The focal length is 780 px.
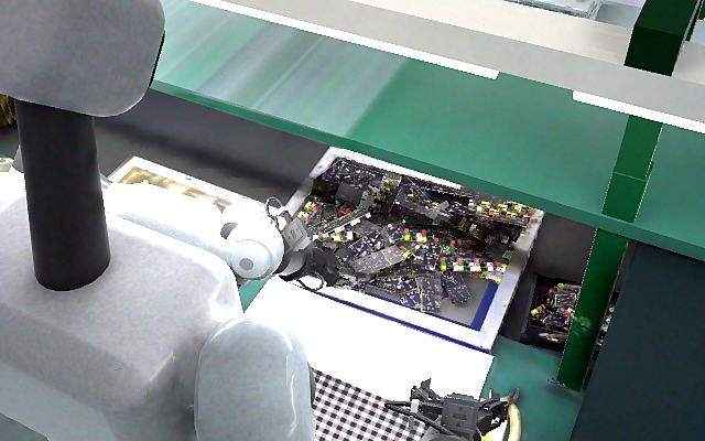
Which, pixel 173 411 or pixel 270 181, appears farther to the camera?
pixel 270 181

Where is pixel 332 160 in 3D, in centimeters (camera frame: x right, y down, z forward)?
(-4.7, -13.9, 179.3)

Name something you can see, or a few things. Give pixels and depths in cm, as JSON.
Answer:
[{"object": "black circuit board strip", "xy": [505, 235], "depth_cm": 156.9}, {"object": "blue edged tray", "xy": [487, 314], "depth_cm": 145.6}]

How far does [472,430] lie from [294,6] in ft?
1.705

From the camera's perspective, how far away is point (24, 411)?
0.833m

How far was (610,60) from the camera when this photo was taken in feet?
2.232

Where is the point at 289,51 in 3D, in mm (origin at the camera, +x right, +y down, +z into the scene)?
(-112, -300, 1377)

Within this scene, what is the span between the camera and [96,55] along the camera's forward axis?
56.6cm

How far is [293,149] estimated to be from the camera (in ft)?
6.096

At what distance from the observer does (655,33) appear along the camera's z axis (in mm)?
641

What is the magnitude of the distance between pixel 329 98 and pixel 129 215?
1.216 ft

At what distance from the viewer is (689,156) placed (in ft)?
3.776

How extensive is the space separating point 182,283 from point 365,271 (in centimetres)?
76.4

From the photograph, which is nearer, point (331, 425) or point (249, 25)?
point (331, 425)

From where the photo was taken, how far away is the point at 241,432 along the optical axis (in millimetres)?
677

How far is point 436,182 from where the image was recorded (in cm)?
172.6

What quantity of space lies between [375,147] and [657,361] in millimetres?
502
